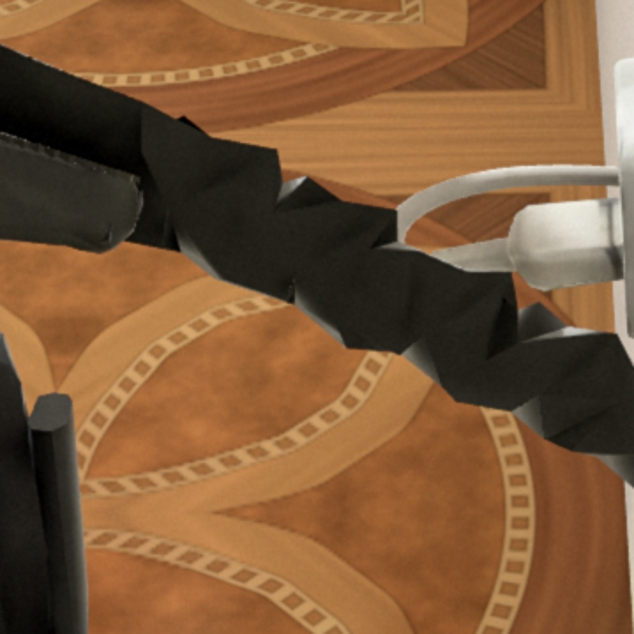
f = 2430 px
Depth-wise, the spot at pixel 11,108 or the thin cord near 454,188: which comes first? the spot at pixel 11,108
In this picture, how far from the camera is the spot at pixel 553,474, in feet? 6 feet
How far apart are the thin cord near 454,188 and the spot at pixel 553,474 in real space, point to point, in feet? 4 feet
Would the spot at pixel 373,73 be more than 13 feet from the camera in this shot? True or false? false
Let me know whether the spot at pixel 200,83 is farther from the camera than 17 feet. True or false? false
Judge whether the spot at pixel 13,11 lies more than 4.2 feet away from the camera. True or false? true
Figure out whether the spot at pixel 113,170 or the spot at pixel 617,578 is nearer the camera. the spot at pixel 113,170
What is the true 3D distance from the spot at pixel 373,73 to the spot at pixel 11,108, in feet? 6 feet
